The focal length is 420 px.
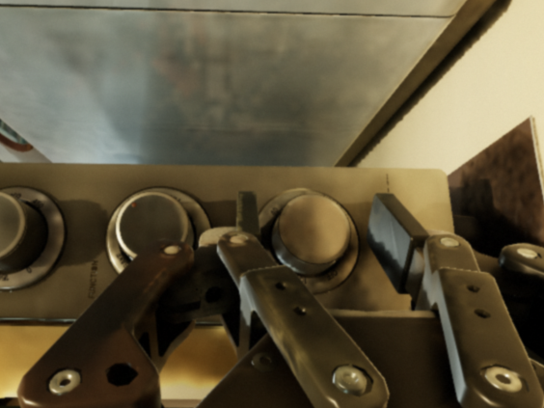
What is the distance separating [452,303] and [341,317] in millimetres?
23

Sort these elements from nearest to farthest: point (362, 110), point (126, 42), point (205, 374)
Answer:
1. point (205, 374)
2. point (126, 42)
3. point (362, 110)

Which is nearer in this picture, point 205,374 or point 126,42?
point 205,374

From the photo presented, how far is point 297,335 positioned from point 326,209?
3.50 inches

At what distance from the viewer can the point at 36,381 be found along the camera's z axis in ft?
0.218

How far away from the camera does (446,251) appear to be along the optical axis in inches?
4.70

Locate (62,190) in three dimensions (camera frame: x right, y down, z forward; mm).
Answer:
(-90, -5, 170)

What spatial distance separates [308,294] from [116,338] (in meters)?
0.040

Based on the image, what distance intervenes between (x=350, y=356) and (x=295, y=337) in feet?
0.033

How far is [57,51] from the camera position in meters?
0.220

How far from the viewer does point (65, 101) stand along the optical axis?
27.5 centimetres

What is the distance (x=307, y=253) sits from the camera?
15.5cm

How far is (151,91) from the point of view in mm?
265

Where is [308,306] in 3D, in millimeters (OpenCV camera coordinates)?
(7, 21, 85)

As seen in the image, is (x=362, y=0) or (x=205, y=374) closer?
(x=205, y=374)

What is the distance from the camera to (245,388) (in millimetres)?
73

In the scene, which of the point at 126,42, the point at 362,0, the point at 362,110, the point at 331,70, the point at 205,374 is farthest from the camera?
the point at 362,110

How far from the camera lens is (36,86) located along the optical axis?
0.254m

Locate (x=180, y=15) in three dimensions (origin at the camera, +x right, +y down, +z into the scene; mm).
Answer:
(-44, -88, 198)

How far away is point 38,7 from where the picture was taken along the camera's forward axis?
18.8 centimetres

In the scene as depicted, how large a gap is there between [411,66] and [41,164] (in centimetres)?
20.1

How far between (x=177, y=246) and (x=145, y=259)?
1.1 centimetres
